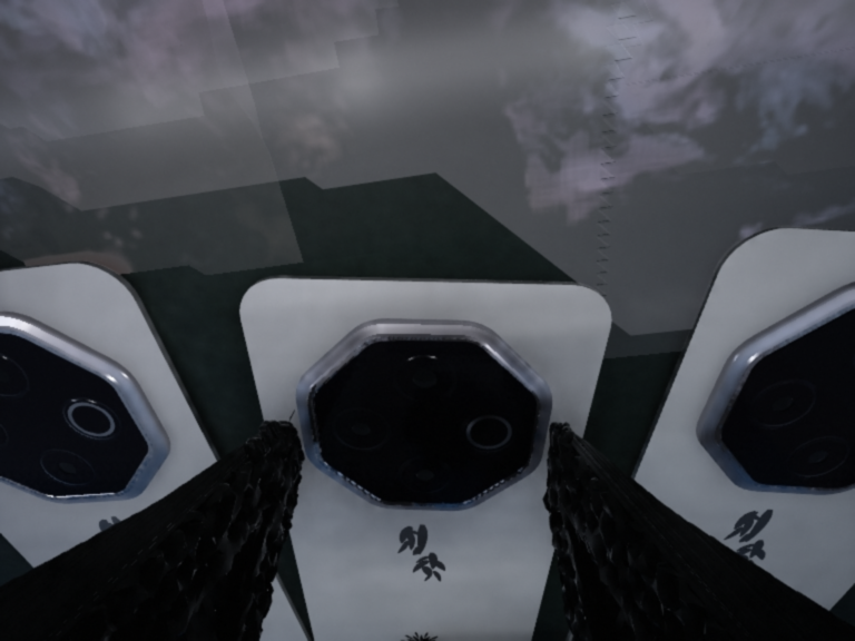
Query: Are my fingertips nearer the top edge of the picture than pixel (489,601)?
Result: Yes
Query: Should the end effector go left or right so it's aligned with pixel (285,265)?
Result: Left
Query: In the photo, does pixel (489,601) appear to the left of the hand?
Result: No
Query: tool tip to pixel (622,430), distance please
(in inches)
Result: Approx. 1.9 in
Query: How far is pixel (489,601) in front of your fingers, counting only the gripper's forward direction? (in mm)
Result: Approx. 6 mm
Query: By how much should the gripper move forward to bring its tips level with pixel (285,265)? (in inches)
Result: Approx. 0.3 in
